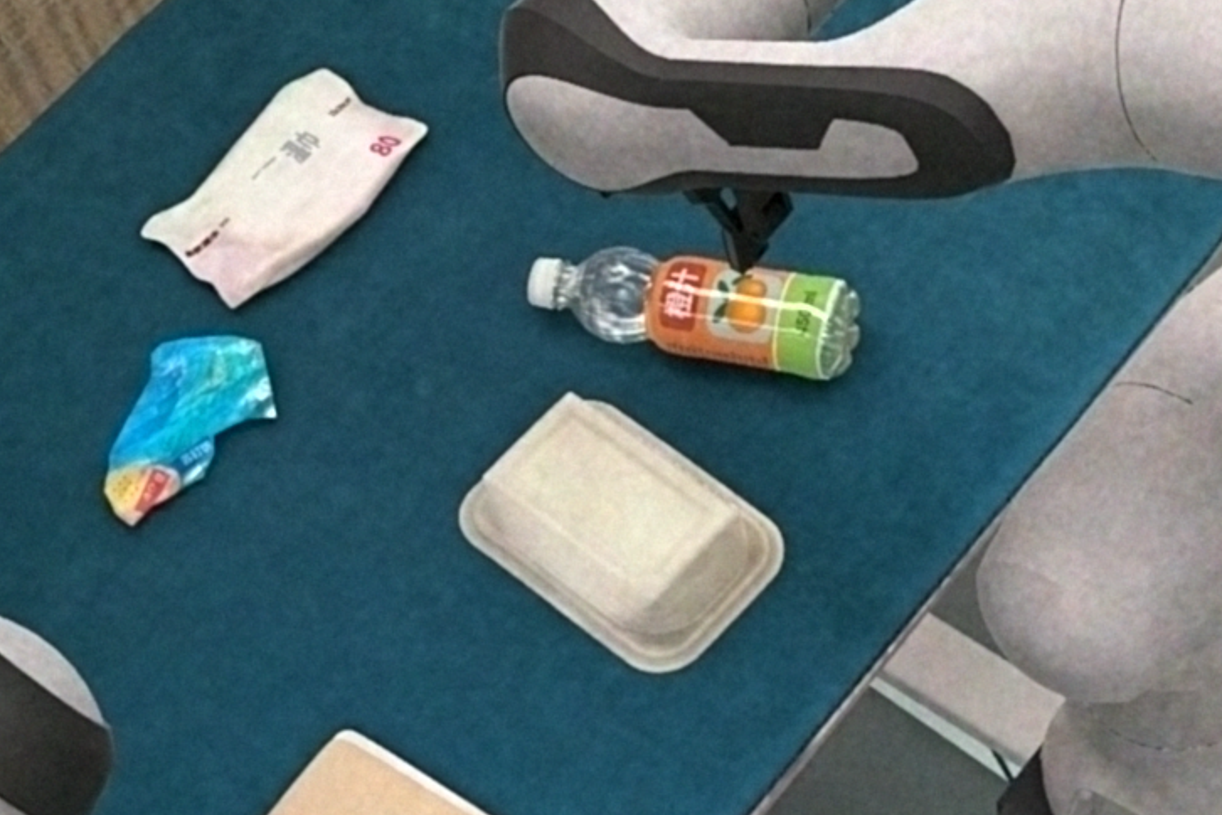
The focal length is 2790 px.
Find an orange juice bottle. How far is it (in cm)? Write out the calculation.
Position in the image: (690, 322)
Opposite edges: (550, 286), (859, 333)
Apparent size = sqrt((859 - 550)^2 + (333 - 286)^2) = 313 px
Real size ≈ 19.6 cm
Depth = focal length * real size / apparent size = 2790 * 19.6 / 313 = 174.7 cm
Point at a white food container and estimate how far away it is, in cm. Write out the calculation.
Position in the image: (610, 507)
Opposite edges: (511, 448), (734, 619)
Apparent size = sqrt((734 - 511)^2 + (619 - 448)^2) = 281 px
Real size ≈ 17.0 cm
Depth = focal length * real size / apparent size = 2790 * 17.0 / 281 = 168.8 cm
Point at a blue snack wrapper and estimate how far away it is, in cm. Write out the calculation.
Position in the image: (189, 369)
Opposite edges: (108, 471), (260, 346)
Apparent size = sqrt((260 - 108)^2 + (471 - 346)^2) = 197 px
Real size ≈ 12.3 cm
Depth = focal length * real size / apparent size = 2790 * 12.3 / 197 = 174.2 cm
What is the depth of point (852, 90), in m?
1.05
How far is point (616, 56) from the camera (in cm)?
111.8
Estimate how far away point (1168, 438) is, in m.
1.22
